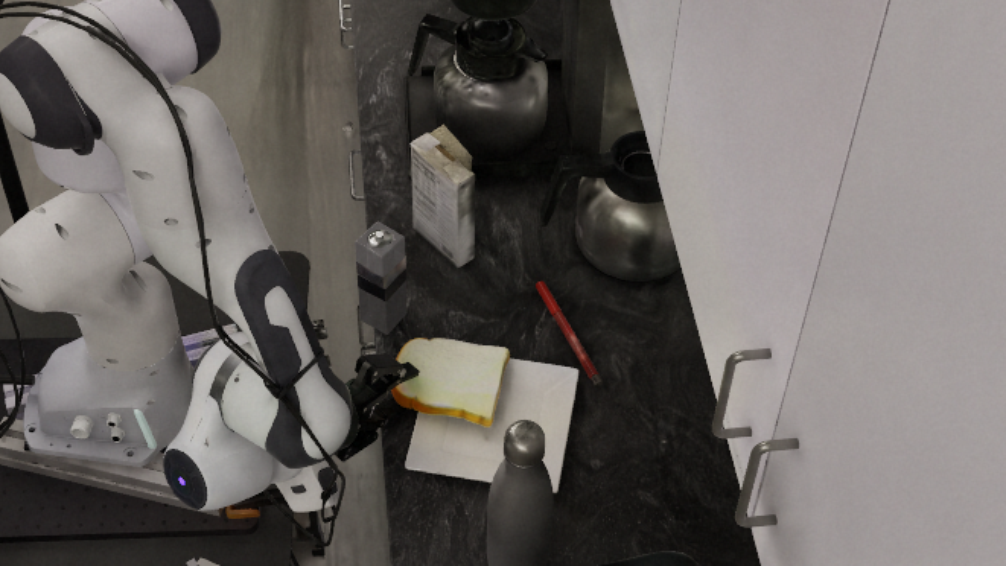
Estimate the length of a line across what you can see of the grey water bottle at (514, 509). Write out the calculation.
True size: about 7.0 cm
Edges: (487, 509), (553, 509)
Size in the image = 553 - 487 = 66 px
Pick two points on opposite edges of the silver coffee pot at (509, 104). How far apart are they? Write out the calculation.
True size: about 16.1 cm
Edges: (434, 84), (547, 90)
Size in the image = sqrt((547 - 434)^2 + (90 - 84)^2) = 113 px
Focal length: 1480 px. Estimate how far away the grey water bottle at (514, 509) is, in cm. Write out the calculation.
Distance from the camera = focal length * true size / size in the image = 1480 * 7.0 / 66 = 157.0 cm
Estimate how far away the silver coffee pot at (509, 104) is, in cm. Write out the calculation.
Distance from the camera = focal length * true size / size in the image = 1480 * 16.1 / 113 = 210.9 cm
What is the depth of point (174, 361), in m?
1.787
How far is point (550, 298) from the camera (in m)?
1.937
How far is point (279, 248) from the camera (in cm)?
314.1
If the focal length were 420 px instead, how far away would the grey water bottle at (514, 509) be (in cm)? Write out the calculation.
Distance from the camera = focal length * true size / size in the image = 420 * 7.0 / 66 = 44.5 cm
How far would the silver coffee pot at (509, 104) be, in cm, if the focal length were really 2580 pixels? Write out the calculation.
Distance from the camera = focal length * true size / size in the image = 2580 * 16.1 / 113 = 367.6 cm
